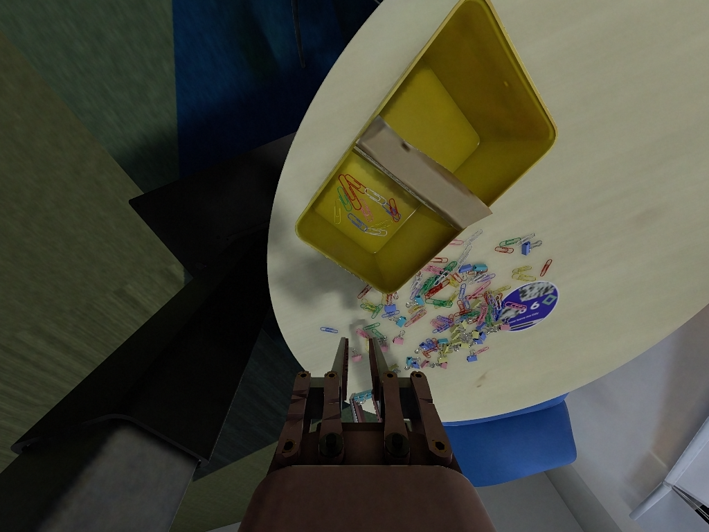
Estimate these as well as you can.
Which of the point at (x=413, y=395) and the yellow plastic box near (x=466, y=125) is the camera farther from?
=> the yellow plastic box near (x=466, y=125)
Check whether the point at (x=463, y=118) lies at a greater depth than the point at (x=372, y=477). Reply YES or NO.
=> YES
What's the straight distance from the yellow plastic box near (x=466, y=125) over to the point at (x=226, y=308)? Round it.
=> 18 inches
How far is the point at (x=449, y=300) located from the point at (x=413, y=395)? Round it.
=> 11 inches
Give the depth of the point at (x=449, y=300) relative to the camera. Round it.
=> 15 inches
I wonder if the point at (x=348, y=500) is further away from the camera than the point at (x=226, y=308). Reply YES or NO.
=> NO
